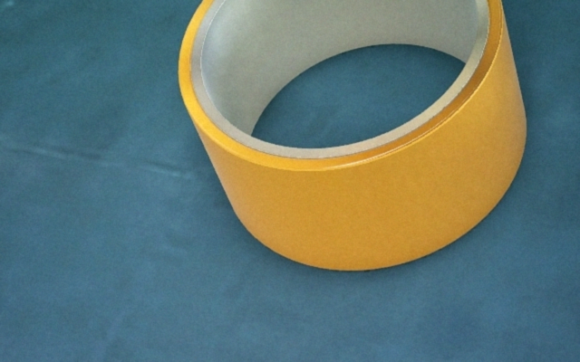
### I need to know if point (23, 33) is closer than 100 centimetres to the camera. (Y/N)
Y

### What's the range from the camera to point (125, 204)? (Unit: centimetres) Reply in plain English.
The distance from the camera to point (125, 204) is 48.9 centimetres.

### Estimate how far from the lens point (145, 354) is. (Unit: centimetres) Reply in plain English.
The camera is separated from point (145, 354) by 45.5 centimetres.

